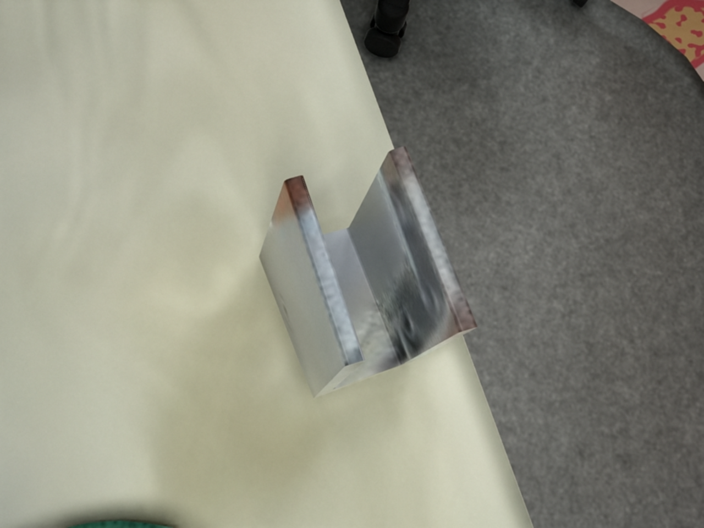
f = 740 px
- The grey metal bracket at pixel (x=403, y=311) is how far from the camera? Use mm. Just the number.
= 172
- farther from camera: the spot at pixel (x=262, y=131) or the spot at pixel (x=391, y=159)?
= spot at pixel (x=262, y=131)
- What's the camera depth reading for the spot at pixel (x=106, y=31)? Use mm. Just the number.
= 210
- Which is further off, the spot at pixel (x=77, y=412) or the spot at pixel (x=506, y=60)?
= spot at pixel (x=506, y=60)
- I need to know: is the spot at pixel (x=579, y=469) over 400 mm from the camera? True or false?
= true
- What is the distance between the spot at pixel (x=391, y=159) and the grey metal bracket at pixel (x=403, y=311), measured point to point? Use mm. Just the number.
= 41
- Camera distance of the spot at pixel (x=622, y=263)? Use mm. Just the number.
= 1064
